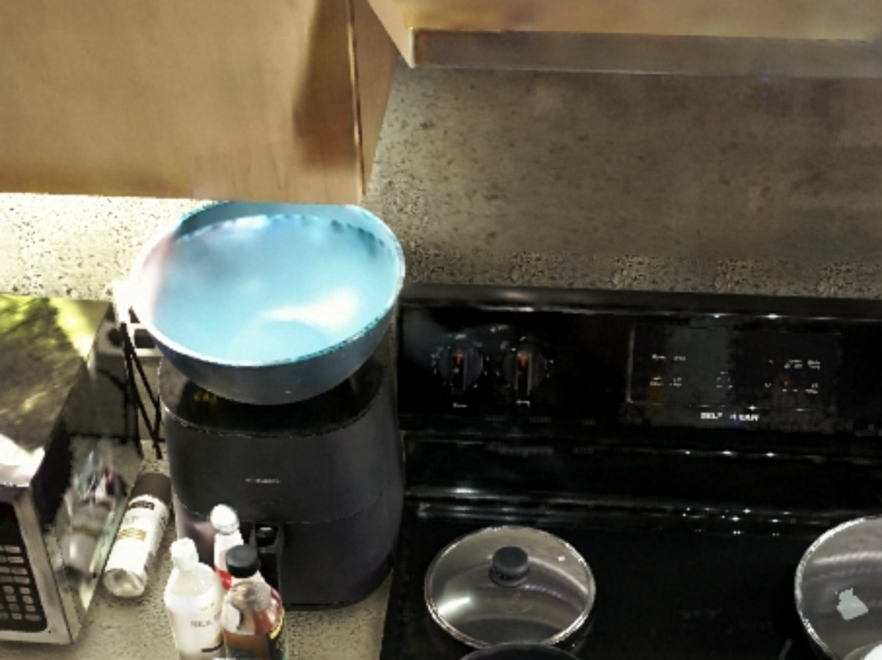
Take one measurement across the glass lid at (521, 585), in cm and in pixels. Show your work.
Physical size ≈ 19.4 cm
Edge pixels: (424, 588), (593, 583)
Size in the image = √((593 − 424)² + (588 − 583)²) = 169 px
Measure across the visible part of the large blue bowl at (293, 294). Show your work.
Physical size ≈ 28.6 cm
Edge pixels: (130, 298), (395, 308)
Size in the image = √((395 − 130)² + (308 − 298)²) = 265 px
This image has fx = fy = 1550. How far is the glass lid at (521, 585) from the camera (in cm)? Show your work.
Depth = focal length × physical size ÷ size in the image = 1550 × 19.4 ÷ 169 = 177.9 cm
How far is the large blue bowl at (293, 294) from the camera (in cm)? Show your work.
Depth = focal length × physical size ÷ size in the image = 1550 × 28.6 ÷ 265 = 167.3 cm
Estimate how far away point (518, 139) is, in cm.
171.2
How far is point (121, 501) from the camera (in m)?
1.94
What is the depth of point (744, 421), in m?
1.77
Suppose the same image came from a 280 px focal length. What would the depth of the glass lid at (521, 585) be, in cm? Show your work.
Depth = focal length × physical size ÷ size in the image = 280 × 19.4 ÷ 169 = 32.1 cm
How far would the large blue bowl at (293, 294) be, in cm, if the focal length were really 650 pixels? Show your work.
Depth = focal length × physical size ÷ size in the image = 650 × 28.6 ÷ 265 = 70.2 cm
